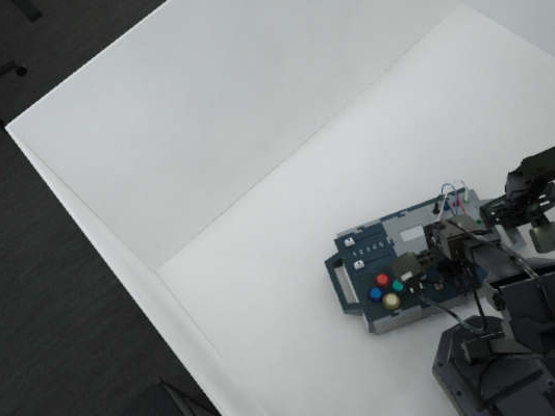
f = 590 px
<question>For pixel (241,210) and pixel (312,372), how much farther from the camera is the first?</question>
<answer>0.7 feet</answer>
<question>Estimate the distance between the camera and pixel (296,212).</question>
<answer>4.7 feet</answer>
<question>Length of the straight line joining pixel (312,372) and pixel (236,295)?</question>
<answer>0.8 feet</answer>
<question>the depth at pixel (353,133)?</question>
<answer>4.9 feet</answer>
